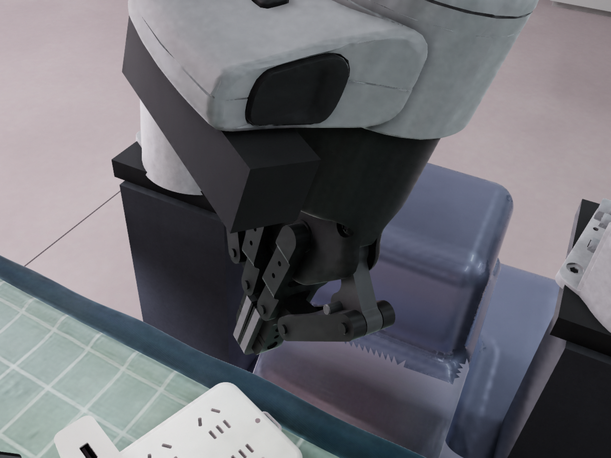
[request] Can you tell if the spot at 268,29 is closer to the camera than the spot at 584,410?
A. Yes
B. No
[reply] A
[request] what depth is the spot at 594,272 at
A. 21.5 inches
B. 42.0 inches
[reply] A
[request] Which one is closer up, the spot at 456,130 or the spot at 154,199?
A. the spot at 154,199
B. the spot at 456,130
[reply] B
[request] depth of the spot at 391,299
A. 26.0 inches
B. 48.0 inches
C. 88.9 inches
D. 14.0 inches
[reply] A
